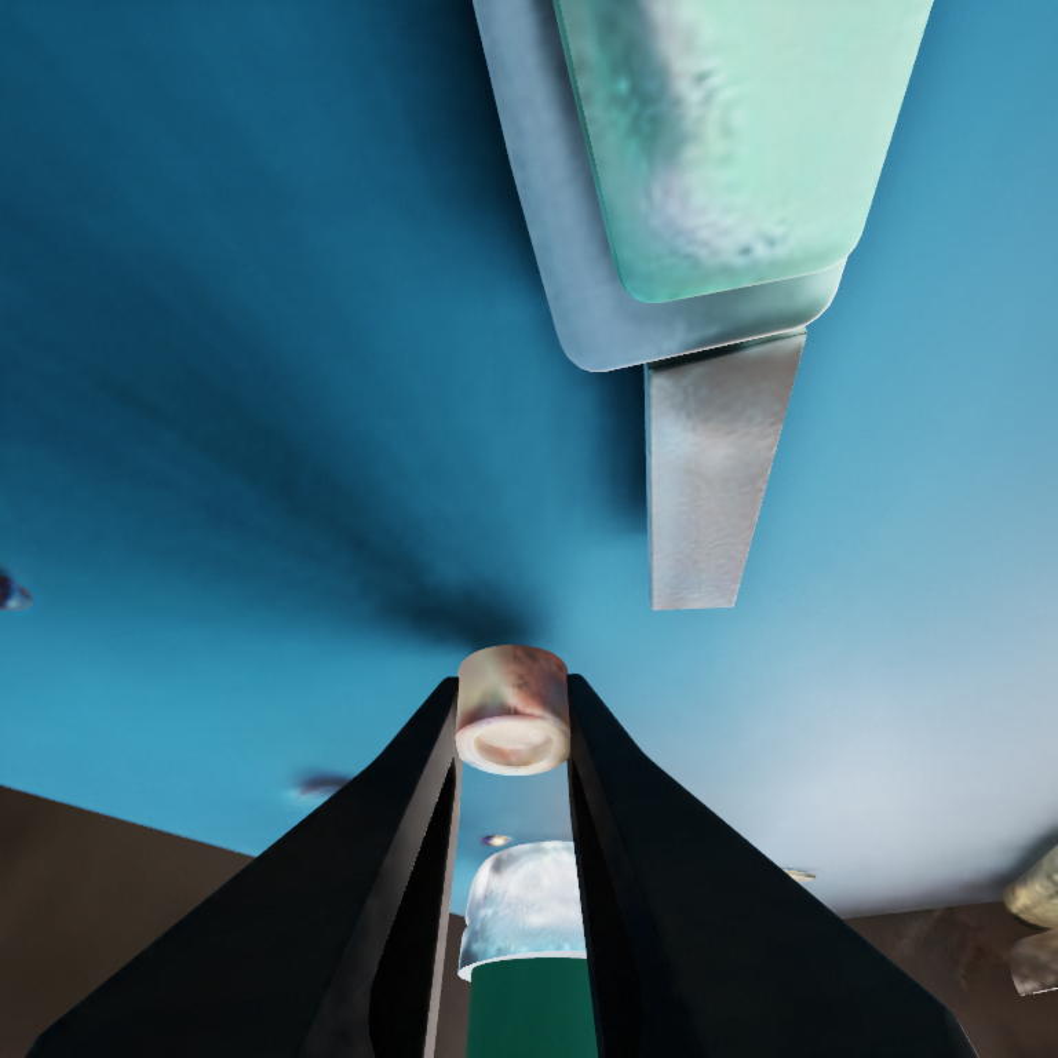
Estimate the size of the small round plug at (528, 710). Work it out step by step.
Real span ≈ 2.0 cm
Edge pixels: (457, 710), (568, 710)
Span in pixels = 568 − 457 = 111 px
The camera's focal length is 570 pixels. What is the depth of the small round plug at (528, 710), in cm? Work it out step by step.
Distance from the camera = focal length × real span / span in pixels = 570 × 2.0 / 111 = 10.3 cm
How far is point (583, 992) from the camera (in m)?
0.174
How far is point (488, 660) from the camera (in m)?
0.105
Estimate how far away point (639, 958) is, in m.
0.054
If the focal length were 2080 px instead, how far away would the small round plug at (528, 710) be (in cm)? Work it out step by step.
Distance from the camera = focal length × real span / span in pixels = 2080 × 2.0 / 111 = 37.5 cm
